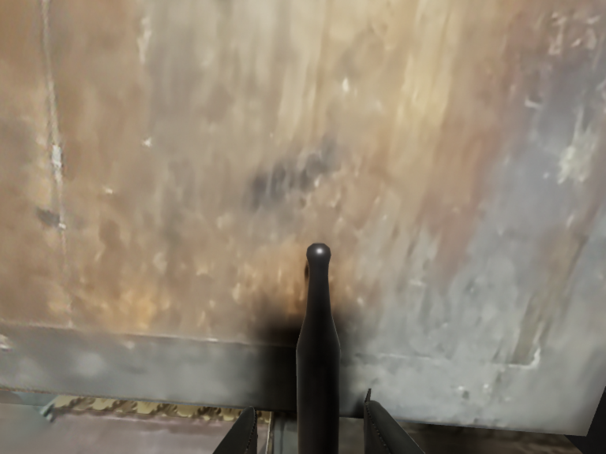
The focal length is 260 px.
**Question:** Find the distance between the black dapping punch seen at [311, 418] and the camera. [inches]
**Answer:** 2.8

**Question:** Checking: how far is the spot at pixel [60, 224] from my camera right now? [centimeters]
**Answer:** 7.3

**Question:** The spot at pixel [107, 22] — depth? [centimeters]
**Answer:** 6.4

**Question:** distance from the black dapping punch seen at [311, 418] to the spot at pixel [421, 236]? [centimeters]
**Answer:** 6.0

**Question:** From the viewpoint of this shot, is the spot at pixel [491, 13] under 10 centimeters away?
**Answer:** yes

